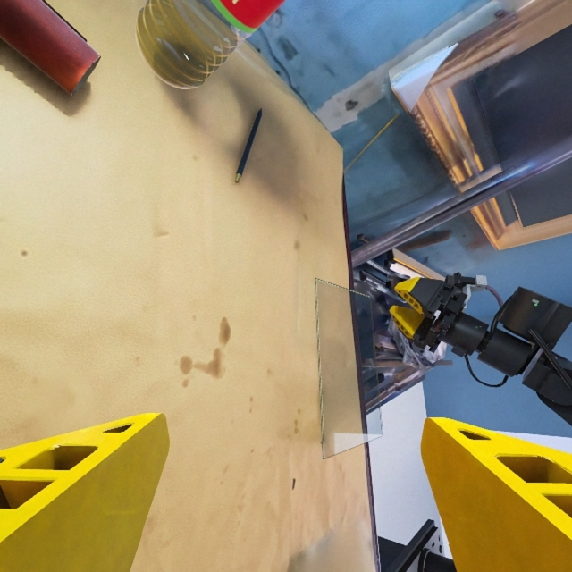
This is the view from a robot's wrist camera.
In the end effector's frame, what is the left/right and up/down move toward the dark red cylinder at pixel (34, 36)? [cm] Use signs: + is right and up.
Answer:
(-18.4, 15.9)
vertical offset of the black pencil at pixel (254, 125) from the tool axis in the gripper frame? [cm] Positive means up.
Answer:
12.8
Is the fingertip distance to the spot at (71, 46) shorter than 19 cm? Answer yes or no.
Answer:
No.
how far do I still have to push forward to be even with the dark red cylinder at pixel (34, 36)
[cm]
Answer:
19.2
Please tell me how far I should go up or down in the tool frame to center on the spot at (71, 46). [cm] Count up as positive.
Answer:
15.6
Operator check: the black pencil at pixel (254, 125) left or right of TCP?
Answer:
left
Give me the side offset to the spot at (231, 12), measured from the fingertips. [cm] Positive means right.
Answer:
-5.5
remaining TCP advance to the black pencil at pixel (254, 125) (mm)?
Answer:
412
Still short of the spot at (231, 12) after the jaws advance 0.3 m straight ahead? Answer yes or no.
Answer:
No.
